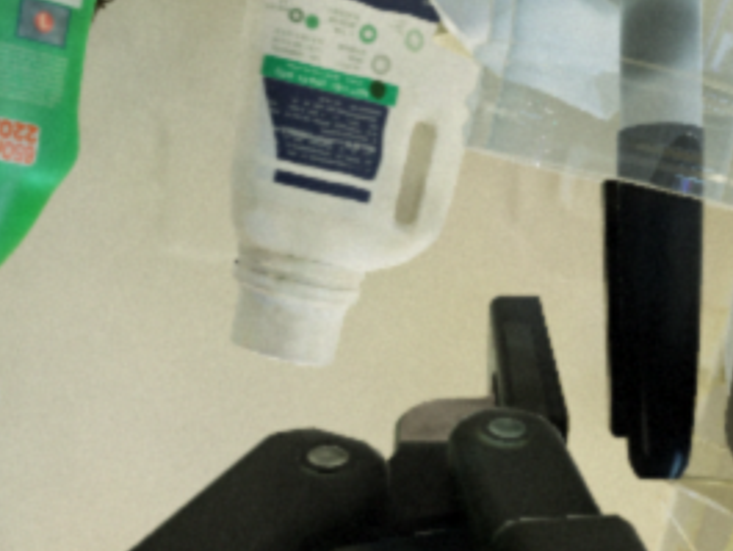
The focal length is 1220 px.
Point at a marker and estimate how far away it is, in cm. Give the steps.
Position in the image: (670, 303)
Edges: (605, 330), (699, 330)
Size in pixels = 699 − 605 = 94 px
Real size ≈ 1.3 cm
Depth = focal length × real size ÷ size in pixels = 1220 × 1.3 ÷ 94 = 16.9 cm
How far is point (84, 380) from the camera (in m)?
0.90
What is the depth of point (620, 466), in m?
1.18
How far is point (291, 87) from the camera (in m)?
0.63
